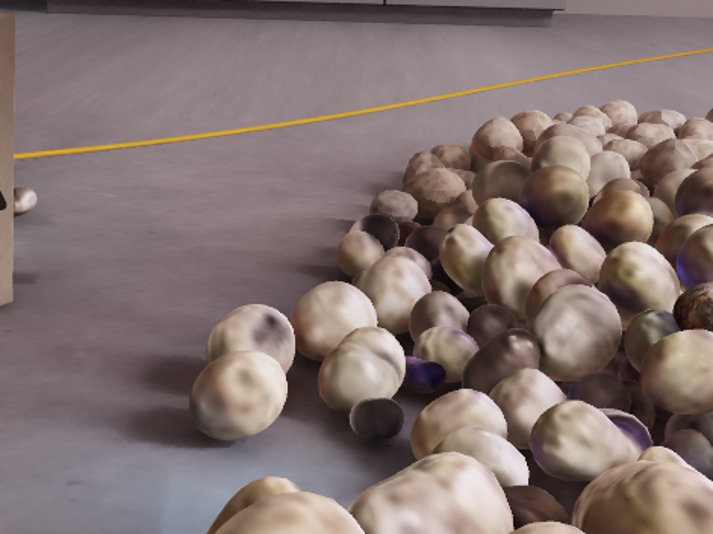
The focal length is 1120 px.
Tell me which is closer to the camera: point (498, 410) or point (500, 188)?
point (498, 410)

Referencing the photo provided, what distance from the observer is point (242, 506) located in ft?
1.263

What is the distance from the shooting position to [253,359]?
20.18 inches

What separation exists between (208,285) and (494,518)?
14.97 inches

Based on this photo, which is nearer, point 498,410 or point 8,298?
point 498,410

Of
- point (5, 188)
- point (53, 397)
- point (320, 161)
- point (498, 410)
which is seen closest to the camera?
point (498, 410)

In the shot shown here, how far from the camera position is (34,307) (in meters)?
0.685

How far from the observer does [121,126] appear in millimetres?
1273

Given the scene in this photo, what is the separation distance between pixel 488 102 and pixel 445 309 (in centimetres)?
95.5

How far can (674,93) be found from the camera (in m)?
1.667

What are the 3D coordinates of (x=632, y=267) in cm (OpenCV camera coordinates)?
(13.8, 0.0, 57.5)

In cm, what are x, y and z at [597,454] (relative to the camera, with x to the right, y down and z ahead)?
(9.9, 7.8, 46.7)

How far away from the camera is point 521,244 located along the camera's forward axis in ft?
2.112

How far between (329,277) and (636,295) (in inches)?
10.01

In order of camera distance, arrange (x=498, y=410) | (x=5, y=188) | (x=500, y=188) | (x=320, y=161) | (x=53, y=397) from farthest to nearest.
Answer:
(x=320, y=161), (x=500, y=188), (x=5, y=188), (x=53, y=397), (x=498, y=410)

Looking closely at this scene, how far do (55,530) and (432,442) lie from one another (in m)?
0.164

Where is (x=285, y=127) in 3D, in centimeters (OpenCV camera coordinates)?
(-8.3, -16.1, 129.9)

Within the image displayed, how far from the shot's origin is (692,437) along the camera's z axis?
482 mm

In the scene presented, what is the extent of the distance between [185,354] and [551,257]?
8.56 inches

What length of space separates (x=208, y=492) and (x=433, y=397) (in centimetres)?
15.4

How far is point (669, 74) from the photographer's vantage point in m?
1.861

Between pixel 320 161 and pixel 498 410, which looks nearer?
pixel 498 410

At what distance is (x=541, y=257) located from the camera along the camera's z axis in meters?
0.647
